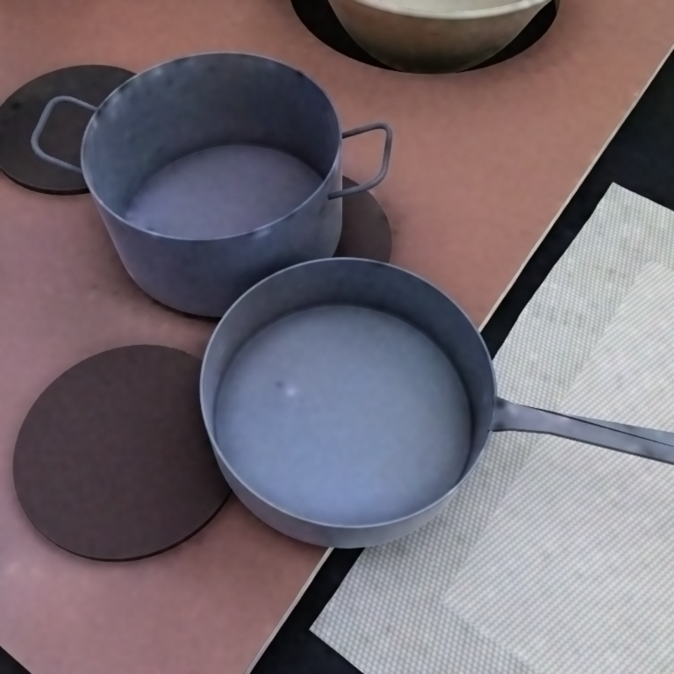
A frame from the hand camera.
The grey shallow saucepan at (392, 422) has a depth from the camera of 12.8 in.
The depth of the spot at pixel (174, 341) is 13.8 in.
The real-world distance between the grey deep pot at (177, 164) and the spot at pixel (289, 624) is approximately 9.4 in.
